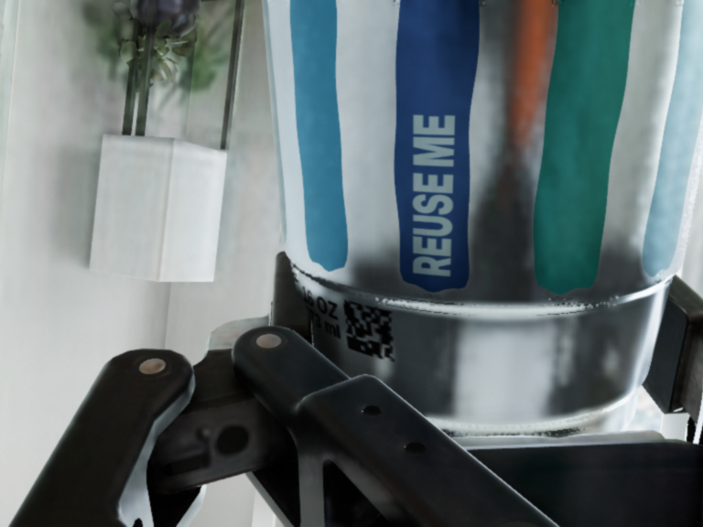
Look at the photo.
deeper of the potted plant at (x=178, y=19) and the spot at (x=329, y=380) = potted plant at (x=178, y=19)
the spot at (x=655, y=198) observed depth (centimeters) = 11.2
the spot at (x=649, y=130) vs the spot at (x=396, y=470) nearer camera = spot at (x=396, y=470)
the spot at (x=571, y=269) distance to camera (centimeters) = 11.0
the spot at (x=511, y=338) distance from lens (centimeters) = 11.4
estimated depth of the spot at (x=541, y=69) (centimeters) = 9.9
